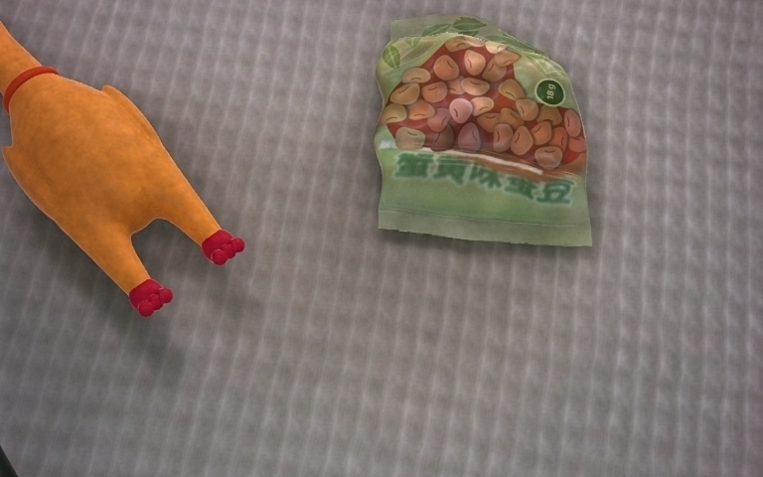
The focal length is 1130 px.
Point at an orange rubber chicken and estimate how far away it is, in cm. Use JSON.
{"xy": [71, 178], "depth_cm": 39.2}
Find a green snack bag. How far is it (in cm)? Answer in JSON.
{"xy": [499, 171], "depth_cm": 41.3}
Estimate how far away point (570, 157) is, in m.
0.419
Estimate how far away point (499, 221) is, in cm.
42.0
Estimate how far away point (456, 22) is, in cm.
45.5
